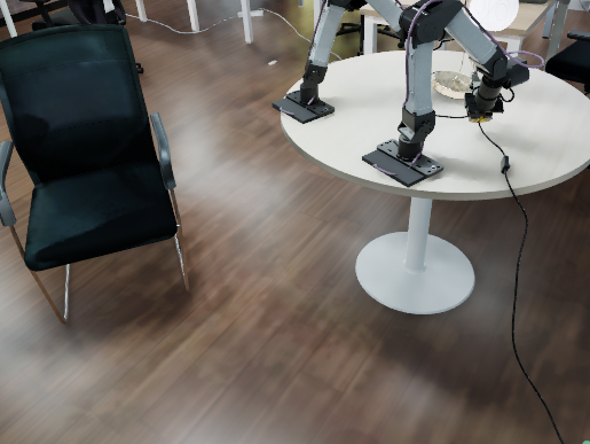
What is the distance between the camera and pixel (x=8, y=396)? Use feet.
About 6.0 ft.

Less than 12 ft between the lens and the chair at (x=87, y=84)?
Yes.

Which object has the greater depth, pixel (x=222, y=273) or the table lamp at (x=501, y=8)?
Pixel (x=222, y=273).

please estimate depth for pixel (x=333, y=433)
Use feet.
About 5.5 ft.

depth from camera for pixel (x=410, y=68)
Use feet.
About 4.2 ft.

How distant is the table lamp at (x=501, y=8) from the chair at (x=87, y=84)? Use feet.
About 4.8 ft.

